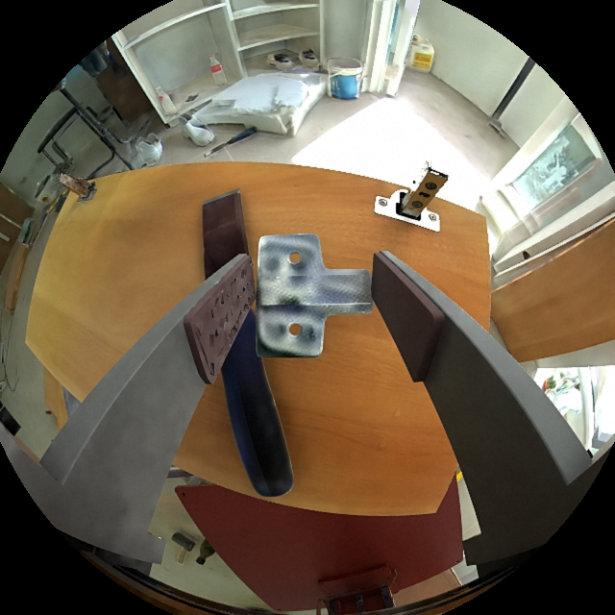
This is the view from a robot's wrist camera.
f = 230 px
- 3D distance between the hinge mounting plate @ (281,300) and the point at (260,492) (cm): 12.1
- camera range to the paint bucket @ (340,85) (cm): 74.4
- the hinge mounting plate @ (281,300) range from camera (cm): 9.5
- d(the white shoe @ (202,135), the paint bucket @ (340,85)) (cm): 70.2
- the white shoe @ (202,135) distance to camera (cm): 74.1
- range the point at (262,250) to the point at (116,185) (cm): 29.4
